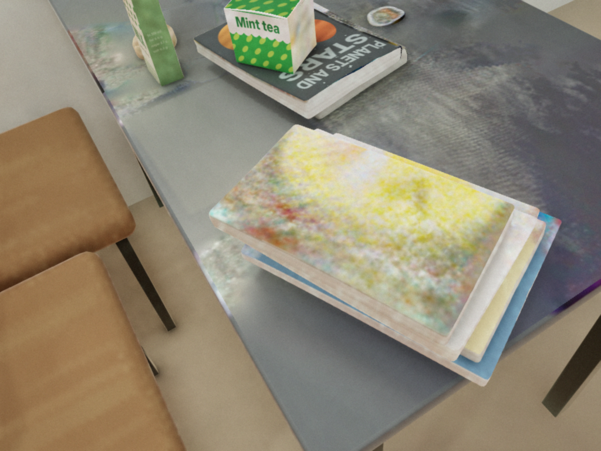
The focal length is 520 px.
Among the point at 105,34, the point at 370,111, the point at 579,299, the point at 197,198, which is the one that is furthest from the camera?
the point at 105,34

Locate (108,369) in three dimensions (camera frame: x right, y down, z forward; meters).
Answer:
(-0.291, 0.217, 0.789)

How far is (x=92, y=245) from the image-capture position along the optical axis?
100.1 cm

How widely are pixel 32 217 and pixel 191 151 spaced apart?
547 mm

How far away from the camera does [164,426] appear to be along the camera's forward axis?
0.730m

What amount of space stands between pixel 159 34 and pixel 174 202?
24.8cm

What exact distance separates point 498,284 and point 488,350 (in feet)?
0.193

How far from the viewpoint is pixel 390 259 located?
0.366 metres

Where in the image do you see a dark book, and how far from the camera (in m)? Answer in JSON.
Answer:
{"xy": [345, 46], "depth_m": 0.668}

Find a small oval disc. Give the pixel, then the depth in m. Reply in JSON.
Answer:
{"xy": [391, 18], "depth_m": 0.783}

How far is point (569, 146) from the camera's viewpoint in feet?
1.906

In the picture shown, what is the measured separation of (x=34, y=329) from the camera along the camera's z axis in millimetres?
847

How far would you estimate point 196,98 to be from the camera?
703 millimetres

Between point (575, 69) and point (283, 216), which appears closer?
point (283, 216)

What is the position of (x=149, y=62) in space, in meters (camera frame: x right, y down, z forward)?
(-0.209, -0.225, 0.722)

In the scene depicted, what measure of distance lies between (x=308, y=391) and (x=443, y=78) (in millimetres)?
452

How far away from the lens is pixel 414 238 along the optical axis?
1.237 feet

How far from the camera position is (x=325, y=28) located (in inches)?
27.74

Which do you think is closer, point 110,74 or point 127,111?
point 127,111

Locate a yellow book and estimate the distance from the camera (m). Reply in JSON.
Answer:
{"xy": [395, 241], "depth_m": 0.376}
